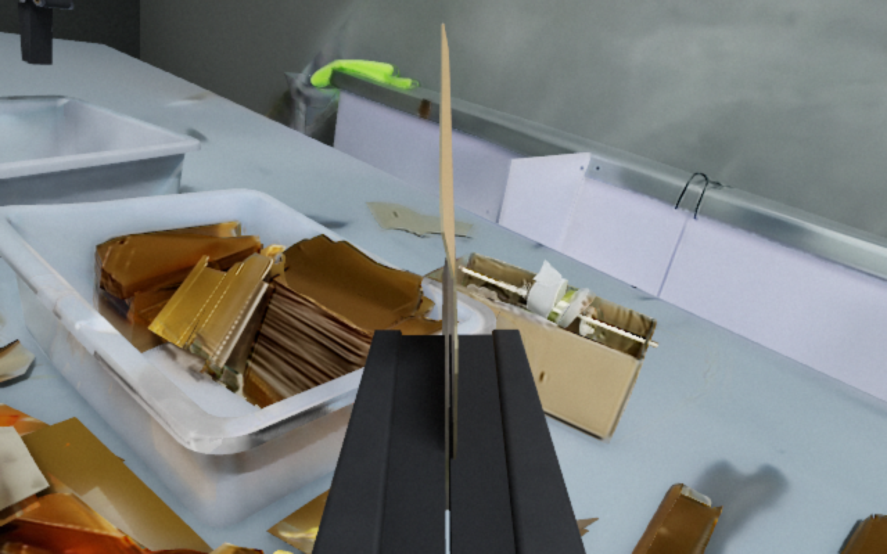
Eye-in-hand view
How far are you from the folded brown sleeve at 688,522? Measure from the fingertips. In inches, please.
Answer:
About 14.4 inches.
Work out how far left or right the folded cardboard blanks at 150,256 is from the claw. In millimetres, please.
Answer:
232 millimetres left, roughly.
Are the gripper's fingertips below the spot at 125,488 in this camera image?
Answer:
No.
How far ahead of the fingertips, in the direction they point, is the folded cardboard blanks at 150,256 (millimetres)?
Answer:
Roughly 311 millimetres.
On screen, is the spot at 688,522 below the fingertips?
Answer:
Yes.
